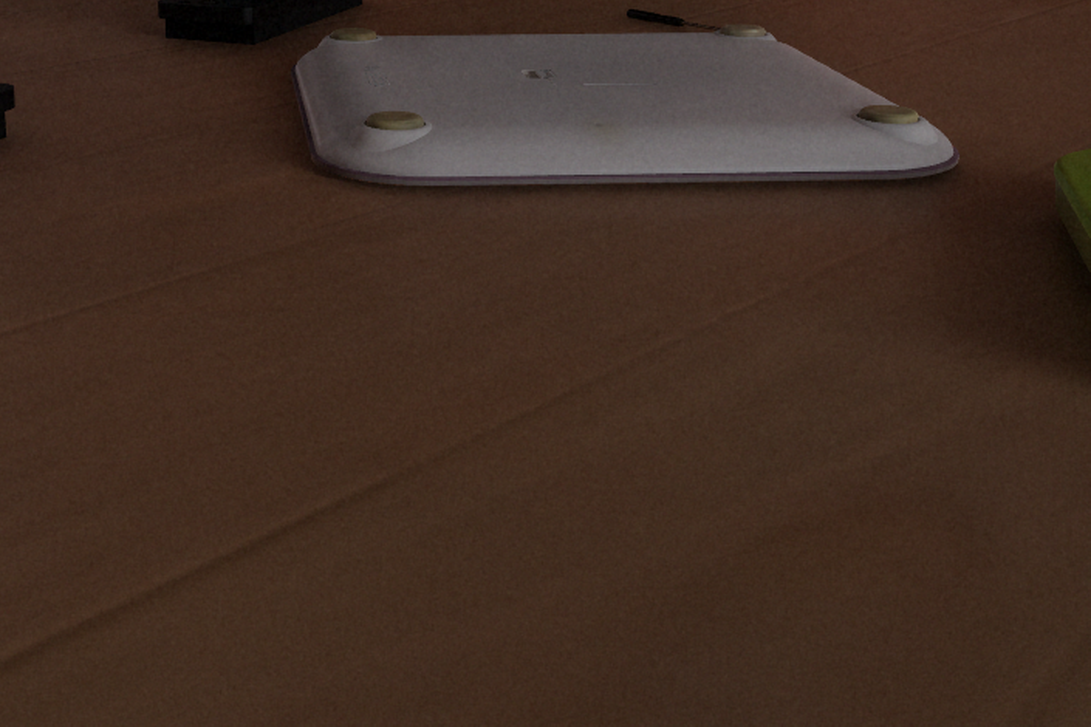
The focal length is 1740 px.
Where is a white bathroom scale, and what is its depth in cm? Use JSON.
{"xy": [398, 118], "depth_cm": 77.7}
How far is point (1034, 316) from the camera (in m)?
0.595
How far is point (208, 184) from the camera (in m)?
0.766
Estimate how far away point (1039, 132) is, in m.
0.861
